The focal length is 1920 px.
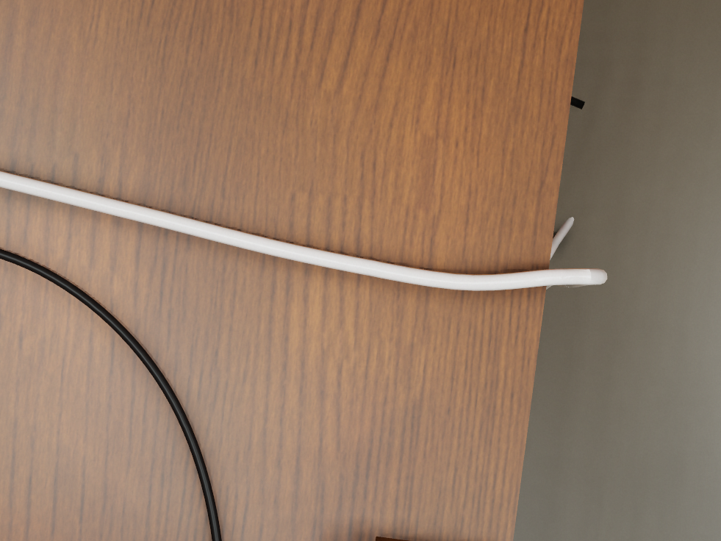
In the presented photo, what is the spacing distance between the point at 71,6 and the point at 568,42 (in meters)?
0.22

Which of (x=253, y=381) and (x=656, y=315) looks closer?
(x=253, y=381)

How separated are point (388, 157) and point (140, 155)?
4.26 inches

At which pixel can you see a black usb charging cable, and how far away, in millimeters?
(108, 316), 828 millimeters

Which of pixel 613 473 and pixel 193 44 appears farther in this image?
pixel 613 473

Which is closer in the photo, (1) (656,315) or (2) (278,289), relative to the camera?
(2) (278,289)

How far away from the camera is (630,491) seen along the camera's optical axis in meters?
1.56

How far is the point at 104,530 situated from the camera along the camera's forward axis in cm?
83.0

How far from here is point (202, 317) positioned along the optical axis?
2.727 feet

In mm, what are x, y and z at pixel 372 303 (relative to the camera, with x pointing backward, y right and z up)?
(-829, 5, -14)

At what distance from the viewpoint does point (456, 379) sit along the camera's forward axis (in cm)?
82.7

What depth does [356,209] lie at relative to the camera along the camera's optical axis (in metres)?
0.83

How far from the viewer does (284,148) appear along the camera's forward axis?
83.2cm

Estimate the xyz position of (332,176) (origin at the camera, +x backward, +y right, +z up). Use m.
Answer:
(-0.831, -0.012, 0.041)

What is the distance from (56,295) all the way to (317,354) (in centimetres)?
11.7

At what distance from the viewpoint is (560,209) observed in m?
1.57

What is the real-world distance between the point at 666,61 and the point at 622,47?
1.46 inches

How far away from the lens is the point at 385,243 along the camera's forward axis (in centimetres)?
83.0
